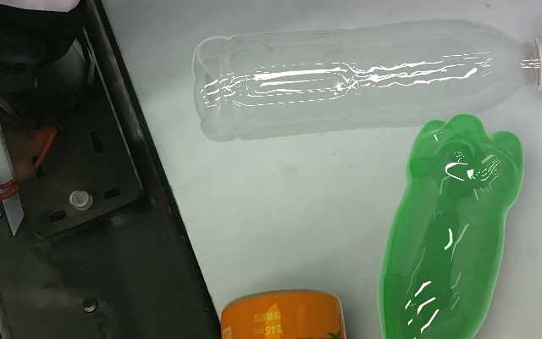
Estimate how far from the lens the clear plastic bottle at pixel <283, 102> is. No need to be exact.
Approximately 61 centimetres
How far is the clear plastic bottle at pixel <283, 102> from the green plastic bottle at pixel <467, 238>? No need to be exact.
Approximately 13 centimetres
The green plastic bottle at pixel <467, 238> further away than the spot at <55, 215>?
No
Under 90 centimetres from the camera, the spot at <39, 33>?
Yes
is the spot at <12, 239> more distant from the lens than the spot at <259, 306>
Yes
